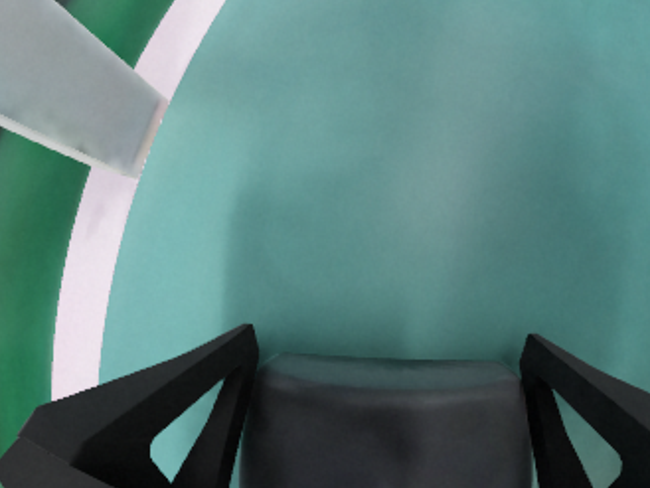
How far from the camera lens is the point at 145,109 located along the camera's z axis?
146 millimetres

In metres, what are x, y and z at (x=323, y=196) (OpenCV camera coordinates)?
(-0.001, -0.018, 0.139)

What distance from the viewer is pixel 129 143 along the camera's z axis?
144 millimetres

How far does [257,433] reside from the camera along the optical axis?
97mm

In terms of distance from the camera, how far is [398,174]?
0.135 m

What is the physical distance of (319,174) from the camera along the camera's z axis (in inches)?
5.53

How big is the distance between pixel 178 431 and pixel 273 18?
0.199 m

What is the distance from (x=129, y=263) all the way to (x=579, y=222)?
0.199 m

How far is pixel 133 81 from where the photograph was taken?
13.2 cm

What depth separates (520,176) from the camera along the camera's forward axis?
12.5cm

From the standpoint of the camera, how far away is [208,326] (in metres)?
0.143

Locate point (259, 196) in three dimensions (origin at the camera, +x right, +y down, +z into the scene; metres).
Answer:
(-0.027, -0.019, 0.144)

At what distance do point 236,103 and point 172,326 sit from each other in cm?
10.1

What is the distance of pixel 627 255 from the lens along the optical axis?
4.44 inches

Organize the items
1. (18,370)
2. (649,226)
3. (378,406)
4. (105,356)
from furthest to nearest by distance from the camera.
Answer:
(18,370)
(105,356)
(649,226)
(378,406)

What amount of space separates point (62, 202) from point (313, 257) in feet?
0.520

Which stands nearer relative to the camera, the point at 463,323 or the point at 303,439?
the point at 303,439

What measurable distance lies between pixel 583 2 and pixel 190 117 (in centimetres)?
21.2

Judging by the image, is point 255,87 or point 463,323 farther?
point 255,87

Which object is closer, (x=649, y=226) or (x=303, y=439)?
(x=303, y=439)

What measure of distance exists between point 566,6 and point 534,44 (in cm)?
4.0

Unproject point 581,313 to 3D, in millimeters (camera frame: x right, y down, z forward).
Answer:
(101, 28, 115)

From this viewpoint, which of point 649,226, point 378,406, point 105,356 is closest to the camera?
point 378,406
